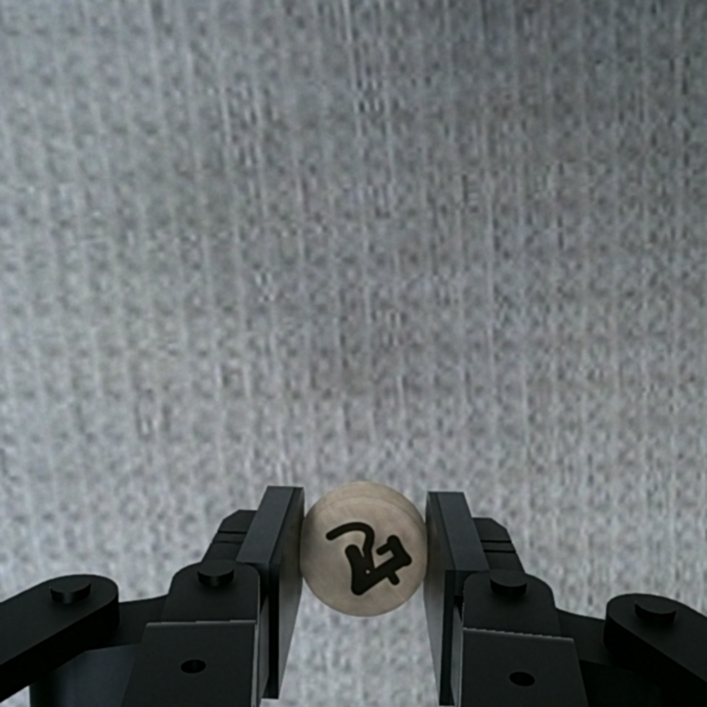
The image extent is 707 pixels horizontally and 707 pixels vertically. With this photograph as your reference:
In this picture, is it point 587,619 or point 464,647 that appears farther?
point 587,619

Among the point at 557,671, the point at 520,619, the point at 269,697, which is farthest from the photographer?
the point at 269,697

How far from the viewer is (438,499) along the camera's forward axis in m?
0.15

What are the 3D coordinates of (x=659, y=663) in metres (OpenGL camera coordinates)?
(0.036, -0.037, -0.096)

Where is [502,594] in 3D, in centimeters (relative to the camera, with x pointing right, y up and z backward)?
(2.0, -3.2, -10.9)

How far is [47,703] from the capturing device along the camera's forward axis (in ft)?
0.34

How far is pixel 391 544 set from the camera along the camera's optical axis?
14.8 cm

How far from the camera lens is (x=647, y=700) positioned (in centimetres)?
10.1

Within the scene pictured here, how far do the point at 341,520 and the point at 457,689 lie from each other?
0.04 m

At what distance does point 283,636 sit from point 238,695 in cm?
5.1

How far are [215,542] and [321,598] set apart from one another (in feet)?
0.09

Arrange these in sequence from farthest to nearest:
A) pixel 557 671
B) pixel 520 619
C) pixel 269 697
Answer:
1. pixel 269 697
2. pixel 520 619
3. pixel 557 671

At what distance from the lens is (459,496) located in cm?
14.9

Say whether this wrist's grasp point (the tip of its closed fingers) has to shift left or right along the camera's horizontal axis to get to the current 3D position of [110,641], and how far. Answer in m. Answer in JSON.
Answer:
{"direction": "left", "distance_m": 0.033}

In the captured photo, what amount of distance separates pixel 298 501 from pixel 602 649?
0.194 feet

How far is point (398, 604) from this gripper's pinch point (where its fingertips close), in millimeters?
12

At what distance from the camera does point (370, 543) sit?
148 millimetres

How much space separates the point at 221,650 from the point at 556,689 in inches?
1.34

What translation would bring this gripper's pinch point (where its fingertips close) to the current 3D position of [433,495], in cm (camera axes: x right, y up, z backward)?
(1.3, 1.1, 0.2)

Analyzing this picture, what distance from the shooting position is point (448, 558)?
12.2cm

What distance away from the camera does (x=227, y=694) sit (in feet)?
0.25

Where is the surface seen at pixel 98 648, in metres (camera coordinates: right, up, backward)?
(-0.032, -0.037, -0.103)

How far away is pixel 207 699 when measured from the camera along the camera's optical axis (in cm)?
7.6
